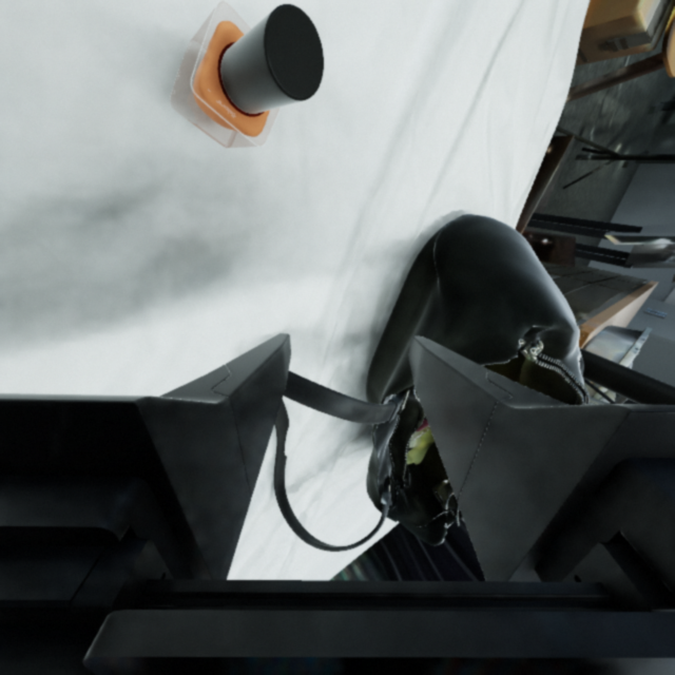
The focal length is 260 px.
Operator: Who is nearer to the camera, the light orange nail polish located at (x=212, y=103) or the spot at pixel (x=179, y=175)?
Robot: the light orange nail polish located at (x=212, y=103)
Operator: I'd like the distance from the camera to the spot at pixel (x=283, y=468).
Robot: 0.278 m
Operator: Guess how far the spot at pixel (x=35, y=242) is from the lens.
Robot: 0.106 m
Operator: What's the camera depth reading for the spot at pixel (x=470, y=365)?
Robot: 0.078 m
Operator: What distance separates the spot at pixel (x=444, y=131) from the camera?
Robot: 0.207 m
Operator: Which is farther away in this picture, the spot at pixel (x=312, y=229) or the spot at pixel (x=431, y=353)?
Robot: the spot at pixel (x=312, y=229)
